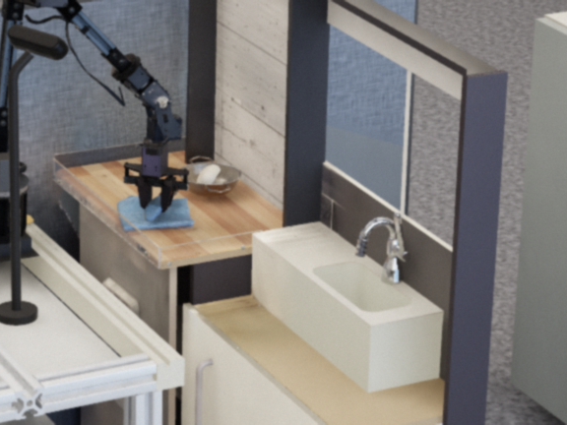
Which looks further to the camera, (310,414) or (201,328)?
(201,328)

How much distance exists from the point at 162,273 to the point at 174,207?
0.538 ft

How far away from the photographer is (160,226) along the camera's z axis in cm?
357.3

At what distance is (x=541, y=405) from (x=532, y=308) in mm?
172

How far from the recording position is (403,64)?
327.1cm

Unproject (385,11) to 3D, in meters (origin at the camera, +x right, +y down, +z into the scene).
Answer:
(0.140, -0.276, 3.293)

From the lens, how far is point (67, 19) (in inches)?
134.60

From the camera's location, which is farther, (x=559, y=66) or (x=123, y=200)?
(x=559, y=66)

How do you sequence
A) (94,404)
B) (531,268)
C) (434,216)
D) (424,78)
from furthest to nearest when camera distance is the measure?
(434,216), (531,268), (94,404), (424,78)

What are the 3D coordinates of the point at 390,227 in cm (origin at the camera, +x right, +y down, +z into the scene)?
(14.8, 2.1, 333.0)

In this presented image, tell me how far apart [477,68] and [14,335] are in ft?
2.456

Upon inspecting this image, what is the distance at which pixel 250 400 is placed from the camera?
3.356 metres

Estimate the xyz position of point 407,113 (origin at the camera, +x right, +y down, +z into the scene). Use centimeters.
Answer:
(16.9, -13.5, 328.2)

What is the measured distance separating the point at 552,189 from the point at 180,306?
654 mm

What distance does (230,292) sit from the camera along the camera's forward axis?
3542 mm

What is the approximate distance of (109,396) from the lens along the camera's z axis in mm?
3132

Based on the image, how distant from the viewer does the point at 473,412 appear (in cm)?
321.7

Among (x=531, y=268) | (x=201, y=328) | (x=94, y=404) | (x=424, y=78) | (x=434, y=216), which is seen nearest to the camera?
(x=424, y=78)

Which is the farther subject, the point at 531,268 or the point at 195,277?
the point at 531,268

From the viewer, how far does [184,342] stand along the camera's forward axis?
11.610 ft

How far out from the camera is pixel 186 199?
367.6cm

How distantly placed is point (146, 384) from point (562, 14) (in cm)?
120.0

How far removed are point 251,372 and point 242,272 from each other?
24.2cm
